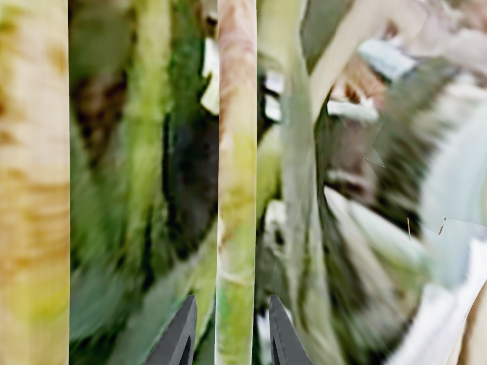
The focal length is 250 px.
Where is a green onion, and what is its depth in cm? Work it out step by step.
Location: (227, 345)
Endpoints: (218, 182), (256, 182)
Size in pixels = 256 - 218 = 38 px
Physical size ≈ 1.8 cm
Depth = focal length · physical size / size in pixels = 250 · 1.8 / 38 = 11.8 cm
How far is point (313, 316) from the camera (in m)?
0.14
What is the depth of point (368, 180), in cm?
15.1
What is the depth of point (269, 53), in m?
0.14
